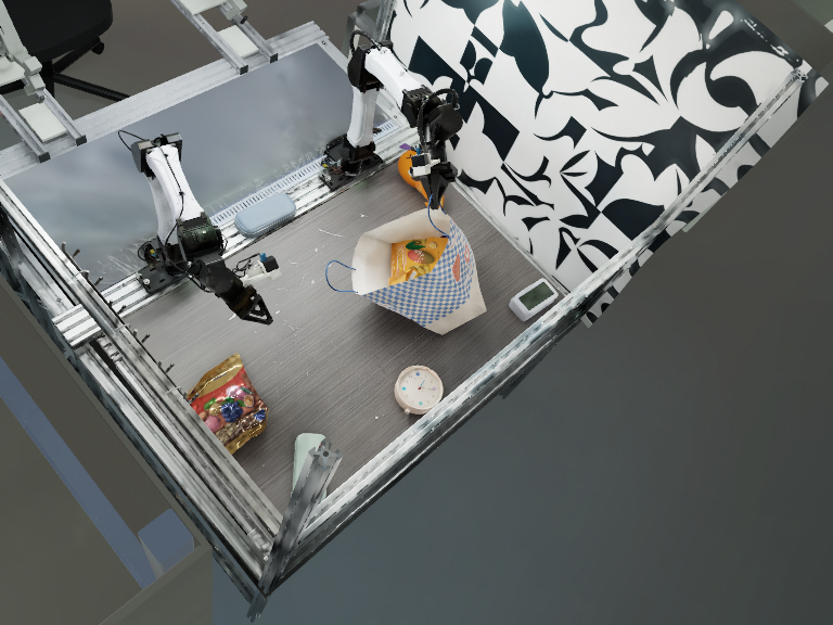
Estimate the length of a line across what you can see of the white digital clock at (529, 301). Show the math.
True span ≈ 13.9 cm
Opposite edges: (514, 312), (551, 286)
Span in the image = √((551 − 514)² + (312 − 286)²) = 45 px
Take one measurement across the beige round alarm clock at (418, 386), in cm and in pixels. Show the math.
True span ≈ 13.0 cm
Opposite edges: (418, 365), (418, 414)
Span in the image = 414 − 365 = 49 px
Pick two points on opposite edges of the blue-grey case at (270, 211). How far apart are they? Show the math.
True span ≈ 17.8 cm
Opposite edges: (236, 229), (292, 201)
Span in the image = √((292 − 236)² + (229 − 201)²) = 63 px
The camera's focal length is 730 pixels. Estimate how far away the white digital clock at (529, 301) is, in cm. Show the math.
Depth = focal length × true span ÷ span in the image = 730 × 13.9 ÷ 45 = 225.5 cm
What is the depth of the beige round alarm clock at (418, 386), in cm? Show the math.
Depth = focal length × true span ÷ span in the image = 730 × 13.0 ÷ 49 = 193.7 cm
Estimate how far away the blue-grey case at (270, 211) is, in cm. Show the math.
Depth = focal length × true span ÷ span in the image = 730 × 17.8 ÷ 63 = 206.3 cm
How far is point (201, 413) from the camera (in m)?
1.722
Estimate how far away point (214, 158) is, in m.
2.117
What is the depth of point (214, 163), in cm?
210.9
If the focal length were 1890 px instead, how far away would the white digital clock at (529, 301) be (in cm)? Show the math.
Depth = focal length × true span ÷ span in the image = 1890 × 13.9 ÷ 45 = 583.8 cm
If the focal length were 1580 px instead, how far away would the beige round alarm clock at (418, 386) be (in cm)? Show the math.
Depth = focal length × true span ÷ span in the image = 1580 × 13.0 ÷ 49 = 419.2 cm
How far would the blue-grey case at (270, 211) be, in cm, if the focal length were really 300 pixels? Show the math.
Depth = focal length × true span ÷ span in the image = 300 × 17.8 ÷ 63 = 84.8 cm
